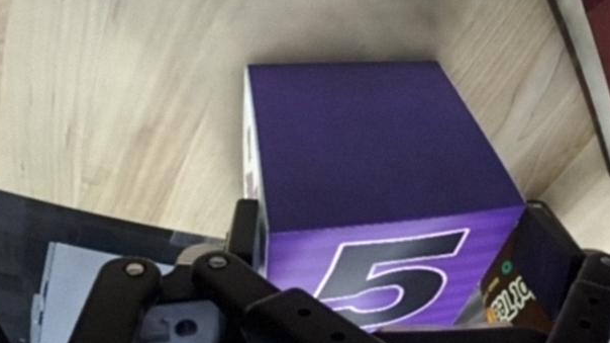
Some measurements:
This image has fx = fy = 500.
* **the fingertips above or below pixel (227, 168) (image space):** Below.
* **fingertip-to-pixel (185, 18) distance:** 4 in.
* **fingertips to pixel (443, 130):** 1 in to the right, 1 in up, 0 in forward.
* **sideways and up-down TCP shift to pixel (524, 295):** 4 in to the right, 3 in down.
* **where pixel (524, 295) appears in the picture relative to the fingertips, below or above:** Below.
